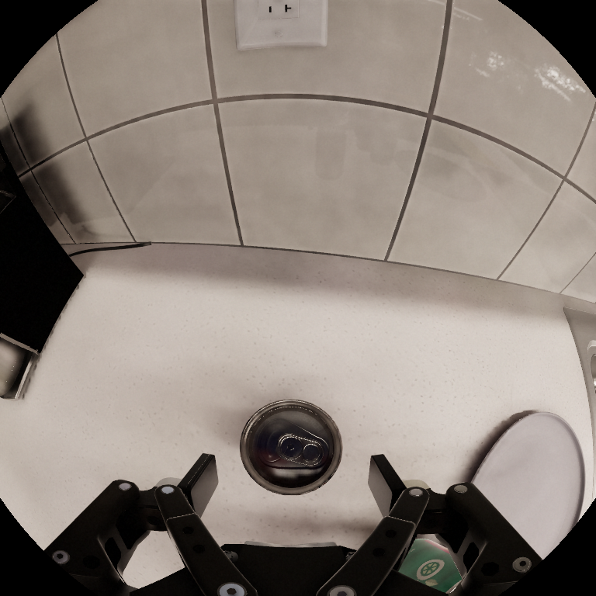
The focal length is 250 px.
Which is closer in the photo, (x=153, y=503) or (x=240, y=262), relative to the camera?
(x=153, y=503)

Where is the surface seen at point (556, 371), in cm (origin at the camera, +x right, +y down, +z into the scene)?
(39.1, 11.1, 21.5)

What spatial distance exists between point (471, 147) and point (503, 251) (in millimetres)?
171

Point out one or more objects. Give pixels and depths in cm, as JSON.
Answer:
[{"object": "soda can", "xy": [295, 430], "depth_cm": 11.9}]

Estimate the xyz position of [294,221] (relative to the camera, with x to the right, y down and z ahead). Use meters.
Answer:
(-0.004, -0.093, 0.292)

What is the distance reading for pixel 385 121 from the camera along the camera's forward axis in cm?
17.5

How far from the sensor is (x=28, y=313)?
203mm

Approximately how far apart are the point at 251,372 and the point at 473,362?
258 mm

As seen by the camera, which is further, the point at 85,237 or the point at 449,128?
the point at 85,237

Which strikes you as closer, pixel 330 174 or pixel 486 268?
pixel 330 174

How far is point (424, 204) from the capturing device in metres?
0.24

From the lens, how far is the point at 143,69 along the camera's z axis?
0.14 m

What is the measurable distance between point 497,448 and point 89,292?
59.0 centimetres

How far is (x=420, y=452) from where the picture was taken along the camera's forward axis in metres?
0.19

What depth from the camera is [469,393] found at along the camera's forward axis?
0.712ft

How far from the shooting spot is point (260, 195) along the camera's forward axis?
267mm

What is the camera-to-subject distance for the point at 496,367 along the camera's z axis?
0.760 ft

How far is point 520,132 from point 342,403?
1.095 feet
